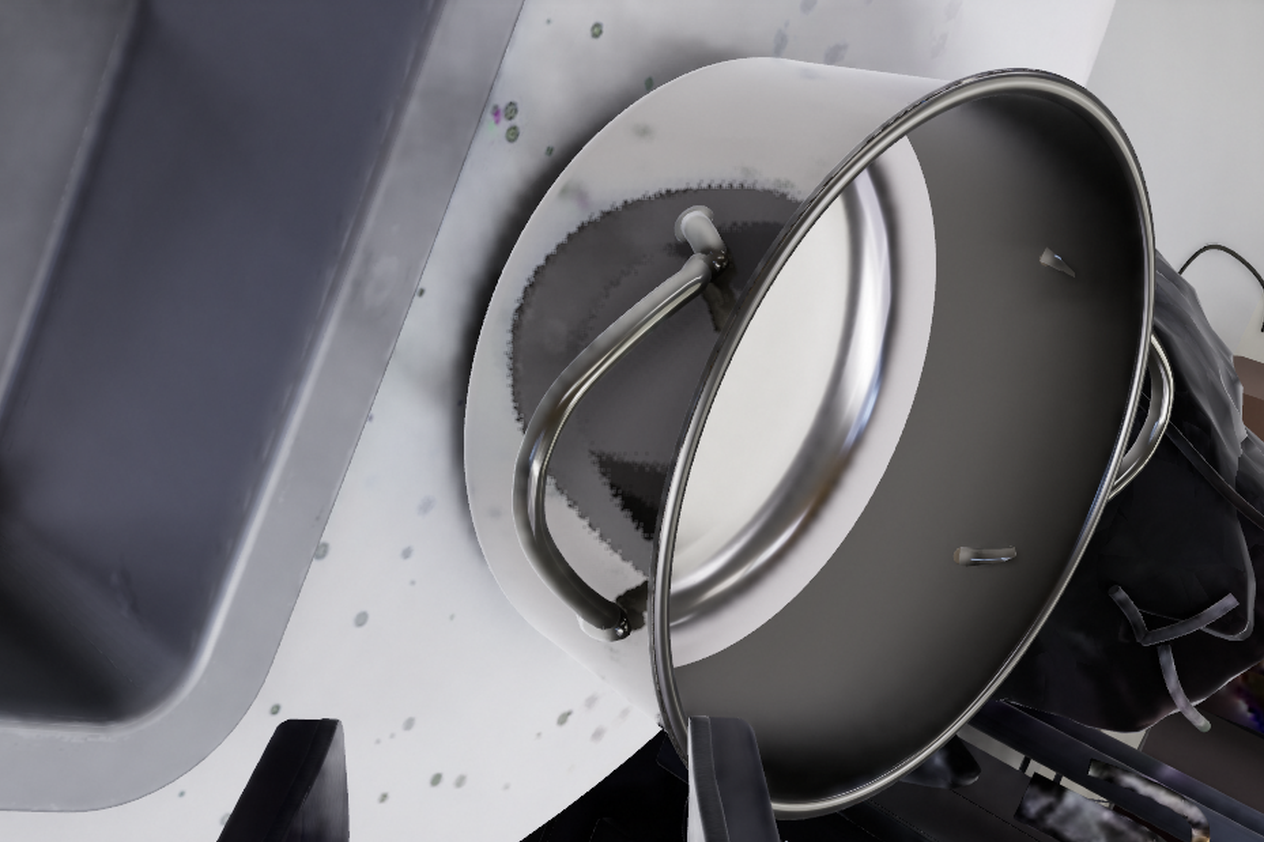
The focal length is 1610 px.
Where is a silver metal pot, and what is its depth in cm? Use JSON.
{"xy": [885, 352], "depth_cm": 34.5}
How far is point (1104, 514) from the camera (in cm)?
100.4
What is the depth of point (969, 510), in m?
0.332
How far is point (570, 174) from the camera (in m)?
0.262
